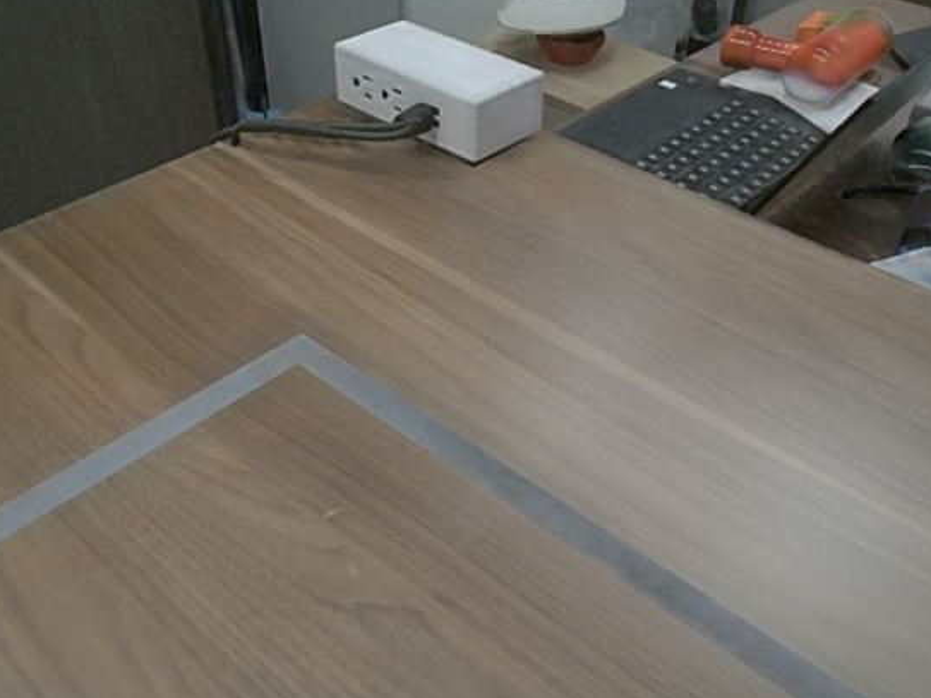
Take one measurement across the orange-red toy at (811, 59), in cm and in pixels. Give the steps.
Physical size ≈ 14.7 cm
Edges: (742, 70), (889, 48)
Size in pixels = √((889 − 742)² + (70 − 48)²) = 149 px
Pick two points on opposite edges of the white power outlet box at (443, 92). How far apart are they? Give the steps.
Physical size ≈ 15.7 cm
Edges: (334, 51), (539, 128)
Size in pixels = √((539 − 334)² + (128 − 51)²) = 219 px
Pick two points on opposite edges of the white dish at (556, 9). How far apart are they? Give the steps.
Physical size ≈ 17.7 cm
Edges: (497, 16), (623, 9)
Size in pixels = √((623 − 497)² + (16 − 9)²) = 126 px
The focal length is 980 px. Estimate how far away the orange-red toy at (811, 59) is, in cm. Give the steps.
Depth = focal length × physical size / size in pixels = 980 × 14.7 / 149 = 96.7 cm
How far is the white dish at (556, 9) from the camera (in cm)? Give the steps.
Depth = focal length × physical size / size in pixels = 980 × 17.7 / 126 = 137.7 cm
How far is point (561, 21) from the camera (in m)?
1.43
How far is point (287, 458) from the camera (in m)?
0.45
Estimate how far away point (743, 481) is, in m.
0.44
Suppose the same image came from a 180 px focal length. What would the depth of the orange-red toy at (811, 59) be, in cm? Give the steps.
Depth = focal length × physical size / size in pixels = 180 × 14.7 / 149 = 17.8 cm
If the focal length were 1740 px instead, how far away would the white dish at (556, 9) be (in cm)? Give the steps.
Depth = focal length × physical size / size in pixels = 1740 × 17.7 / 126 = 244.4 cm
